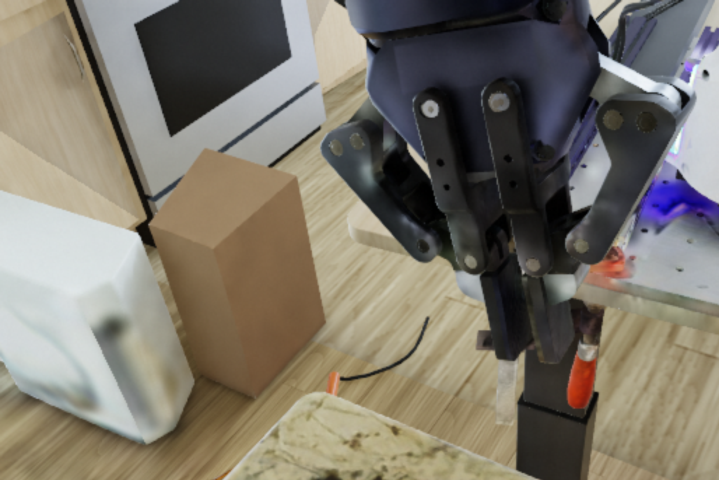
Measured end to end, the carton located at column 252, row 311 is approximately 1.8 ft.
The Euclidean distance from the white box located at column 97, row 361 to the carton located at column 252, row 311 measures 1.1 ft.
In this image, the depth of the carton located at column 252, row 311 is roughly 5.6 ft.
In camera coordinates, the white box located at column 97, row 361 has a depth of 5.2 ft.
